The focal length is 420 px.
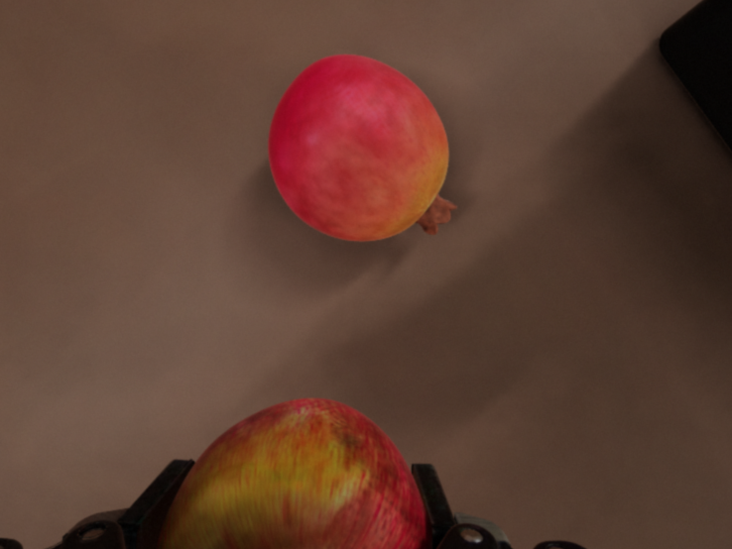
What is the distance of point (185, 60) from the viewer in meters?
0.220

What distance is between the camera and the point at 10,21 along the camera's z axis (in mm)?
215

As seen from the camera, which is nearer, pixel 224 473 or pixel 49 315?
pixel 224 473

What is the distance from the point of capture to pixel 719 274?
0.239 m

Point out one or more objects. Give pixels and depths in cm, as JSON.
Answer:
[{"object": "pink red fruit", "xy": [347, 147], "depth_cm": 15.5}]

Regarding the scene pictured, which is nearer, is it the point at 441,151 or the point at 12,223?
the point at 441,151

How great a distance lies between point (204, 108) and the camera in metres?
0.222

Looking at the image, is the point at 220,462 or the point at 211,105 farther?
the point at 211,105

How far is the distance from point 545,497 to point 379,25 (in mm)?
274

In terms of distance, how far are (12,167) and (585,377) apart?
32.6 cm

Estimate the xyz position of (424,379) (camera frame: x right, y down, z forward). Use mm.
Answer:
(32, 57, 232)

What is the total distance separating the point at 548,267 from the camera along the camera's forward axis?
0.234m

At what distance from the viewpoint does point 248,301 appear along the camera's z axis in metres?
0.226

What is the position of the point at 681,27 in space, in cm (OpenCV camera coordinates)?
(15.7, -12.3, 21.1)

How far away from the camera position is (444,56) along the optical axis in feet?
0.746

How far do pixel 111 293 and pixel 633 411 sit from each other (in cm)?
29.2

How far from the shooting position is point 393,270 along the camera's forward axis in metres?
0.229

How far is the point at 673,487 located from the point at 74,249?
13.92 inches
